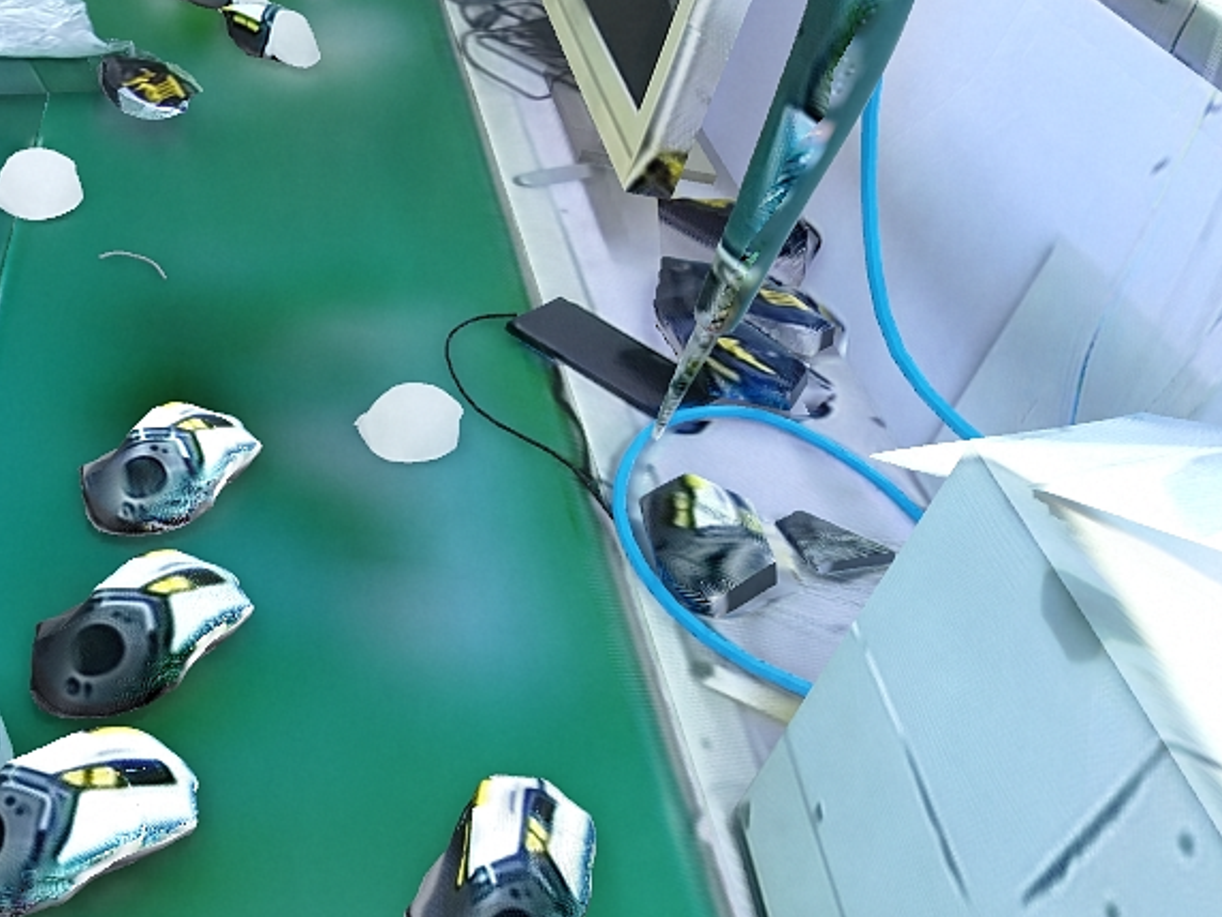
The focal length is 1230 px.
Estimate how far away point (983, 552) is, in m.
0.479
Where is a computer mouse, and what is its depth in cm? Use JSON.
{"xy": [139, 644], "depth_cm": 59.8}
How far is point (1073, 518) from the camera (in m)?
0.467
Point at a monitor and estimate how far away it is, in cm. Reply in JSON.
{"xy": [637, 80], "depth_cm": 104.5}
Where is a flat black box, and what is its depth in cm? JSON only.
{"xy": [599, 358], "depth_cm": 94.9}
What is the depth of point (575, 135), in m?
1.254
